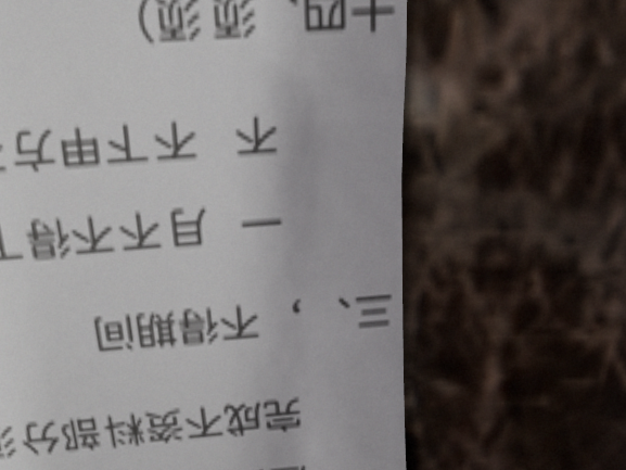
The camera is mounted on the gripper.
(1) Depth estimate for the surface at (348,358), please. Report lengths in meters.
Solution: 0.068 m.
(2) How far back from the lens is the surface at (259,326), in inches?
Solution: 2.6 in.
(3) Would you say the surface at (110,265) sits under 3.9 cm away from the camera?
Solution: No.
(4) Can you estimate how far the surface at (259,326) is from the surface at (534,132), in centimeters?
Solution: 2.8 cm.
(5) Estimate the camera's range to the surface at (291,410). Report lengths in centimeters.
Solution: 6.9 cm.
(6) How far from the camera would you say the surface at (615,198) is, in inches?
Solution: 2.7 in.
